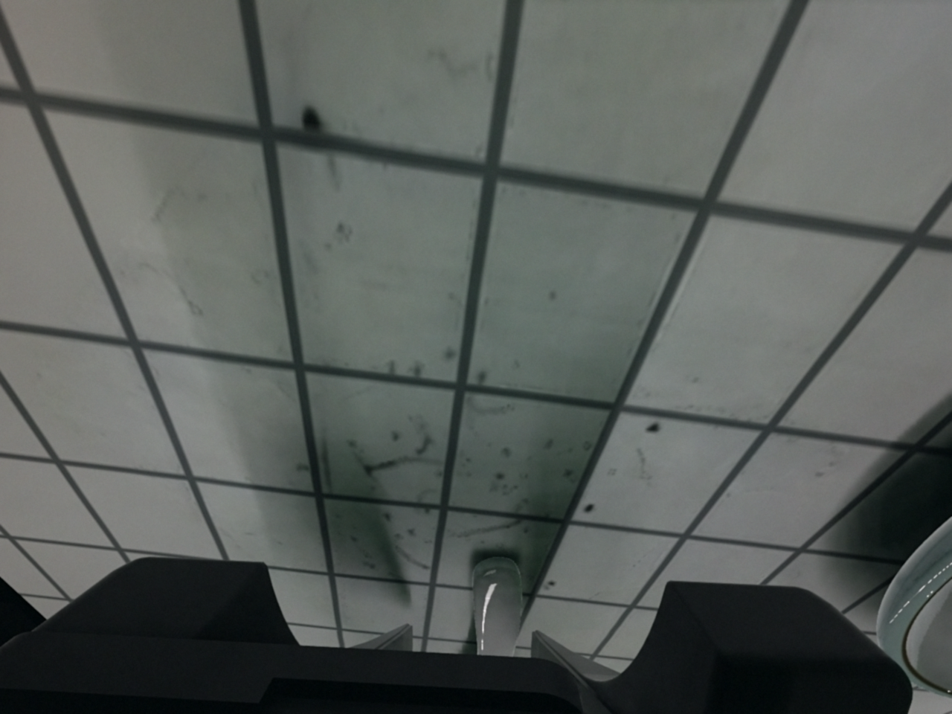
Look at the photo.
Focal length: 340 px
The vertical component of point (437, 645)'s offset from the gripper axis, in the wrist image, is 3.3 cm down.
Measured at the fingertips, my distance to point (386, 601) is 3.7 cm.
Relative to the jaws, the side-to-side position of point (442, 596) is 1.2 cm left.
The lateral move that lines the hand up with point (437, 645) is 1.7 cm left.
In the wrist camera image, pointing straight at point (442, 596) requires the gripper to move up.
